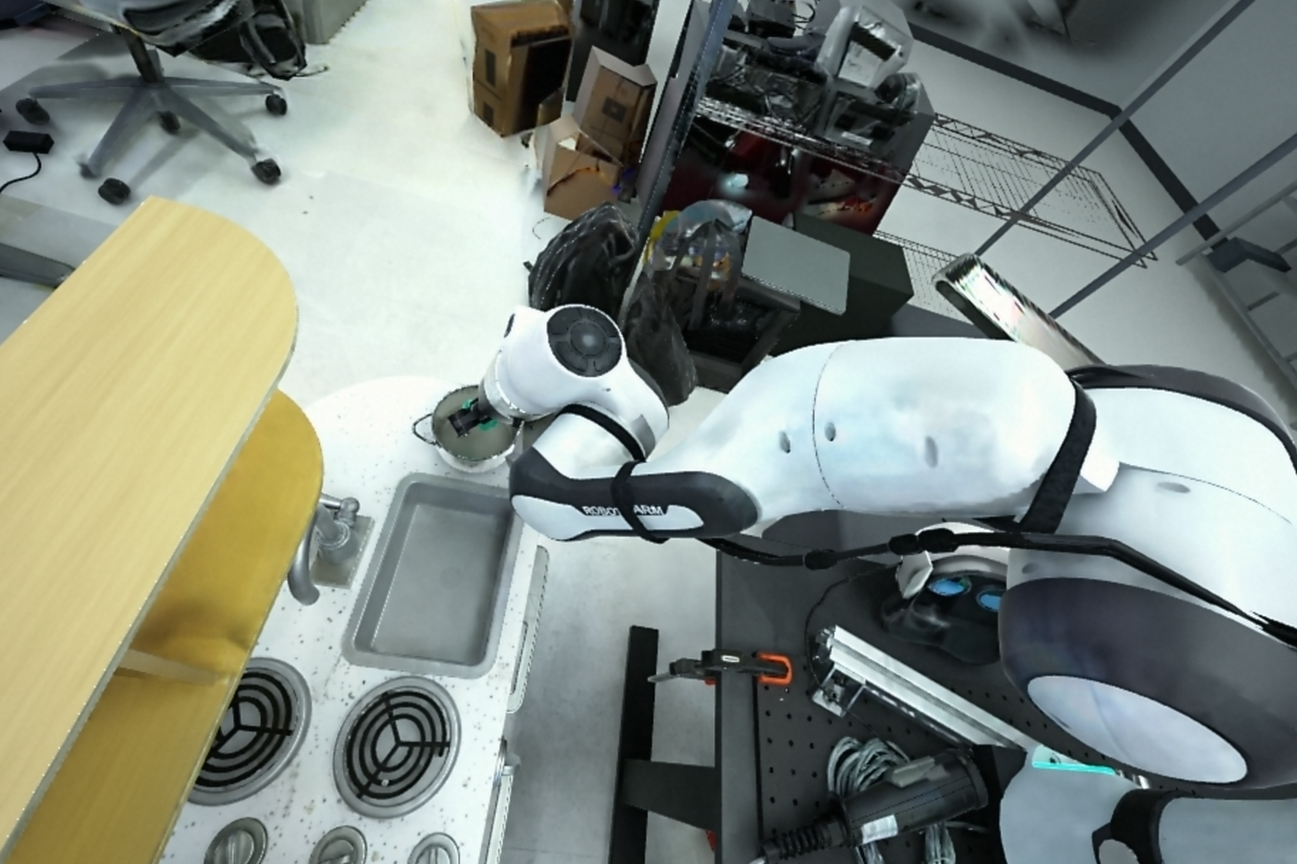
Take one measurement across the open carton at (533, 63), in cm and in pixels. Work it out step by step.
Physical size ≈ 38.6 cm
Endpoints: (472, 65), (569, 62)
Apparent size = √((569 − 472)² + (65 − 62)²) = 97 px
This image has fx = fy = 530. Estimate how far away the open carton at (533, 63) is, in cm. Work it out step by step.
Depth = focal length × physical size / apparent size = 530 × 38.6 / 97 = 210.9 cm
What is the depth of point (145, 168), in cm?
164.2
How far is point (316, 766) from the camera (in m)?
0.578
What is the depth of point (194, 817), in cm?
53.4
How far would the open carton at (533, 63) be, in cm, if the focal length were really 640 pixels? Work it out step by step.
Depth = focal length × physical size / apparent size = 640 × 38.6 / 97 = 254.7 cm
